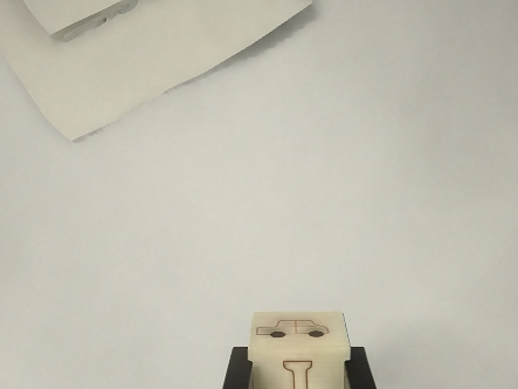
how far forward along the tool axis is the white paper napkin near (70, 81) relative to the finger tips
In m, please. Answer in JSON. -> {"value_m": 0.100}
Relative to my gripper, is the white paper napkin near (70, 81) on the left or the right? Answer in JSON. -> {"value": "left"}
